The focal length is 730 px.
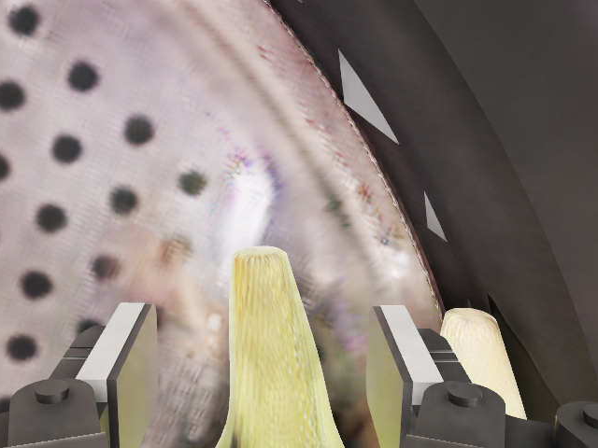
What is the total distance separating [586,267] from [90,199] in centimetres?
10.8

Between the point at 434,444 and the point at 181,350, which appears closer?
the point at 434,444

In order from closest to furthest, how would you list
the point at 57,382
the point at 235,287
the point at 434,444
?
1. the point at 434,444
2. the point at 57,382
3. the point at 235,287

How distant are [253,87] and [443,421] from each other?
0.300 ft

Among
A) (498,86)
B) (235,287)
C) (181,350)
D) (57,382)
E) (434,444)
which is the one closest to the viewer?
(434,444)

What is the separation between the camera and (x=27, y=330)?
17.5 cm

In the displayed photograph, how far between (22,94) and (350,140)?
7.5 centimetres

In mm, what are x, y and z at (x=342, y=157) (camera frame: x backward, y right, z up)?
(-171, 10, 16)

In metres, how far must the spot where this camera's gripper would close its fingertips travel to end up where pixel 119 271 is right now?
0.045

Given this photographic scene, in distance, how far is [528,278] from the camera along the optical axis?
15.4 centimetres

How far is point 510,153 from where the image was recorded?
13.5 centimetres

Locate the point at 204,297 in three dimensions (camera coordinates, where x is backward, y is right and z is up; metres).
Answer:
(-0.178, -0.023, -0.018)

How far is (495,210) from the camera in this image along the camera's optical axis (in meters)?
0.151

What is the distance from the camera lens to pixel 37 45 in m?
0.161

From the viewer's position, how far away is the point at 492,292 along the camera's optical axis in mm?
171

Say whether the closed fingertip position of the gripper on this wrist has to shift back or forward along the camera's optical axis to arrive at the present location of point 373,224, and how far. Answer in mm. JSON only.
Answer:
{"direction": "forward", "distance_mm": 25}

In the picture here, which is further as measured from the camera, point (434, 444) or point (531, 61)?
point (531, 61)

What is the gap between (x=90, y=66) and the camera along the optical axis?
0.534ft

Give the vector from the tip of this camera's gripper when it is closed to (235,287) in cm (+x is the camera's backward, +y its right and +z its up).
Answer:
(-0.5, -0.6, 1.4)

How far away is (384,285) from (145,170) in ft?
0.210

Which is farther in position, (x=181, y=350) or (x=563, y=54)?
(x=181, y=350)

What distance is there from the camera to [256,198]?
0.570 ft

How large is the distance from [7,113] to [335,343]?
9.5 centimetres

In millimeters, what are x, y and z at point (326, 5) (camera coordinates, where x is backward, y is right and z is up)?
(-154, 6, 46)

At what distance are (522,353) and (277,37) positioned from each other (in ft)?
0.299

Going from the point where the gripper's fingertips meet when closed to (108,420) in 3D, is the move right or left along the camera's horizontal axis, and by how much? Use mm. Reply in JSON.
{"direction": "left", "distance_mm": 23}

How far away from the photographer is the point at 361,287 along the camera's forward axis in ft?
0.593
